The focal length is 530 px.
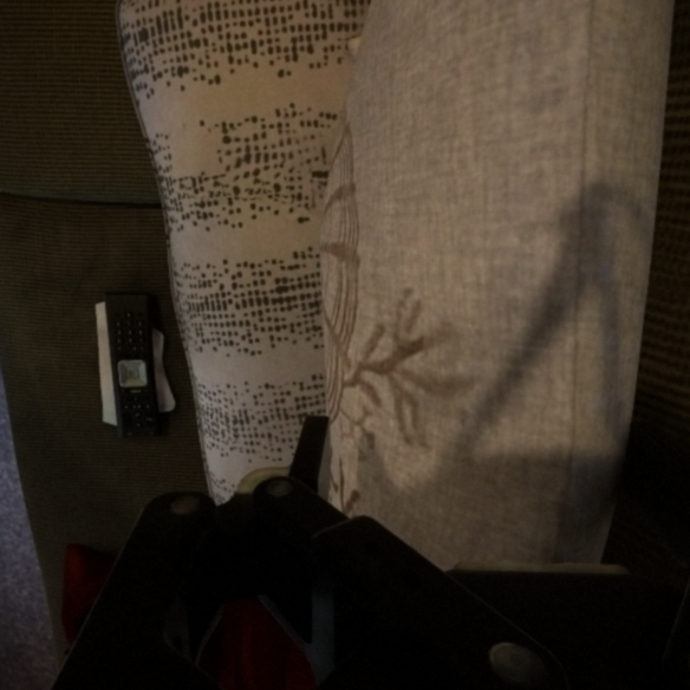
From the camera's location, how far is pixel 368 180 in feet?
0.592

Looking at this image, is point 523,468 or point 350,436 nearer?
point 523,468

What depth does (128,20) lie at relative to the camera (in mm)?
462

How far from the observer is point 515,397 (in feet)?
0.434

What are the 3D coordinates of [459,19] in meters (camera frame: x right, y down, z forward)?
(0.028, -0.079, 0.128)

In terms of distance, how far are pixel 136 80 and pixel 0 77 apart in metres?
0.224

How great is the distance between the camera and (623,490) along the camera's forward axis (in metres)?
0.151

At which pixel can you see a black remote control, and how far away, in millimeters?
(131, 312), 665 millimeters

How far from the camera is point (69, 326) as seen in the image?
693 mm

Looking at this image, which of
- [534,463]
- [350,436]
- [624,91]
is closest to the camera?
[624,91]

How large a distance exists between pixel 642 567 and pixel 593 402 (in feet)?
0.672

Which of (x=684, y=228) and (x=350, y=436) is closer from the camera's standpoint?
(x=350, y=436)

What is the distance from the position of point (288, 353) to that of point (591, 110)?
0.413 m

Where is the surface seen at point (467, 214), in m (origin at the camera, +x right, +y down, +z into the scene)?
(0.032, -0.034, 0.136)

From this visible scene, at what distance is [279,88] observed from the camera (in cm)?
44.6

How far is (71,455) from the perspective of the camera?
0.752 meters

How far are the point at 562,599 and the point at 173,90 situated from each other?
0.491m

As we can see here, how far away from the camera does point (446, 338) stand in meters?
0.147
